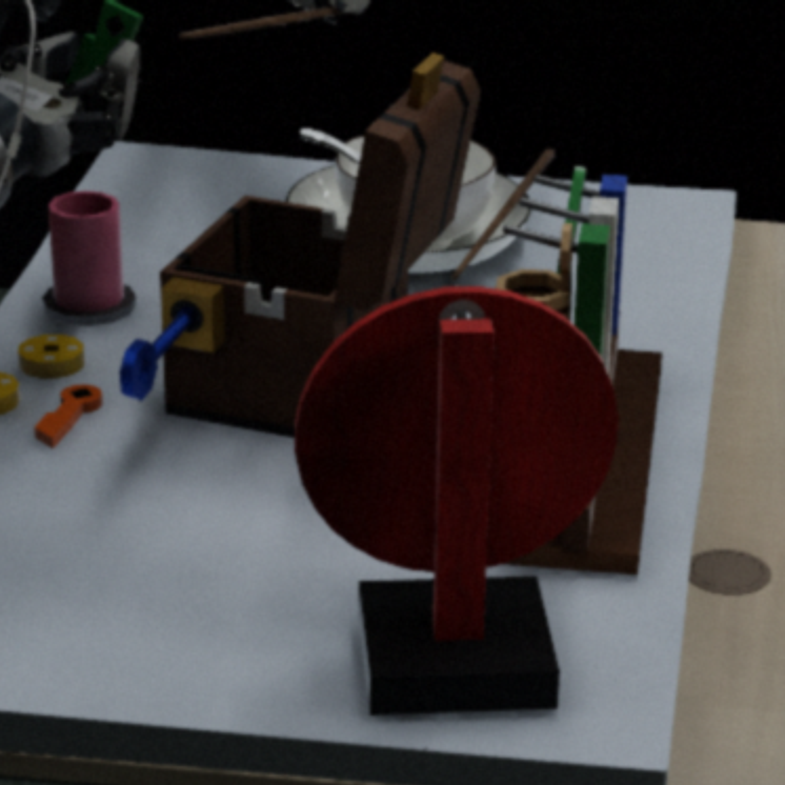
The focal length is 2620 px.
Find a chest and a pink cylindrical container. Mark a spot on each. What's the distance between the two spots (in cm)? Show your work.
Chest: pixel (274, 278), depth ≈ 175.5 cm
Pink cylindrical container: pixel (87, 304), depth ≈ 178.4 cm
Offset in the image plane ≈ 13.2 cm
Depth offset = 178.4 - 175.5 = 2.9 cm
Distance = sqrt(offset in the image plane^2 + depth offset^2) = sqrt(13.2^2 + 2.9^2) = 13.5 cm
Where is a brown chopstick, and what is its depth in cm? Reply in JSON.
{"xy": [203, 32], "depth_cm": 171.8}
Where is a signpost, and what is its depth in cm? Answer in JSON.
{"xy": [447, 649], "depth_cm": 139.8}
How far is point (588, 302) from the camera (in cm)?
146.6
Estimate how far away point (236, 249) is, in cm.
172.7
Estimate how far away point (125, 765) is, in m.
1.381
